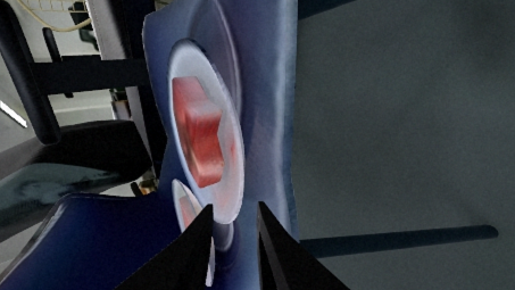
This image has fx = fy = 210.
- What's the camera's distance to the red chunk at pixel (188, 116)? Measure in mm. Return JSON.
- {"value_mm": 157}
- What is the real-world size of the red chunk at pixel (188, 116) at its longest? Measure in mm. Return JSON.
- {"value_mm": 93}
